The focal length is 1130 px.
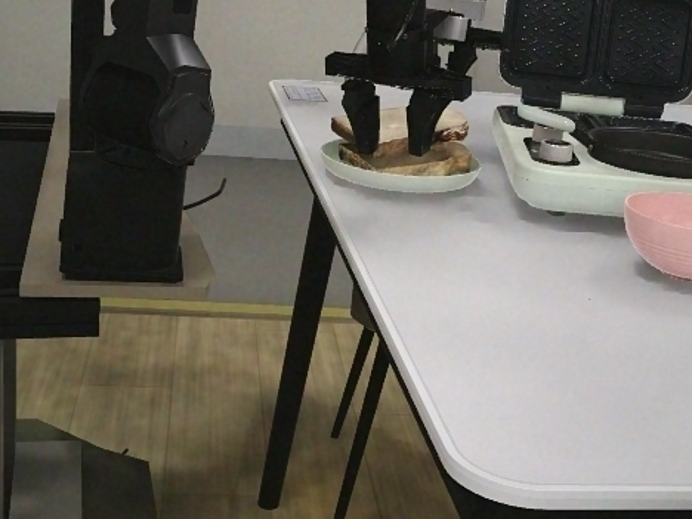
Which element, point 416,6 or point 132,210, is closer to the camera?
point 132,210

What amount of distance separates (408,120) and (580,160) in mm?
194

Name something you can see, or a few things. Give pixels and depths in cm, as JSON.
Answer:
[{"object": "furniture", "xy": [374, 385], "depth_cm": 184.8}, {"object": "black round frying pan", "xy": [664, 144], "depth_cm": 127.0}, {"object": "light green plate", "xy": [345, 172], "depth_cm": 121.3}]

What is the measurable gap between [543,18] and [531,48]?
0.131ft

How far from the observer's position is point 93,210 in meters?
0.865

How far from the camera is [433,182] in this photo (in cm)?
119.6

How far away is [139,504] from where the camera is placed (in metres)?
1.364

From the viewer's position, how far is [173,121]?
837 millimetres

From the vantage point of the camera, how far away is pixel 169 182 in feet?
2.851

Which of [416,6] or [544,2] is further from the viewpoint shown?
[544,2]

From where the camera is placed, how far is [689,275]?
3.250 ft

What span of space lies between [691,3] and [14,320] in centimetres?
96.2

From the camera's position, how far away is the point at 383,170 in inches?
47.91

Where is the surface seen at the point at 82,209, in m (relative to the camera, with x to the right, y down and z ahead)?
(-0.201, -0.038, 0.863)

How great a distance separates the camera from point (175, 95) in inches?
32.65

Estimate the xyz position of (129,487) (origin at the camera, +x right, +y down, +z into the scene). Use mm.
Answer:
(-267, 280, 1400)

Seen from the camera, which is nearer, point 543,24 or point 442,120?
point 442,120

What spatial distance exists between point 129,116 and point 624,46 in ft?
2.662
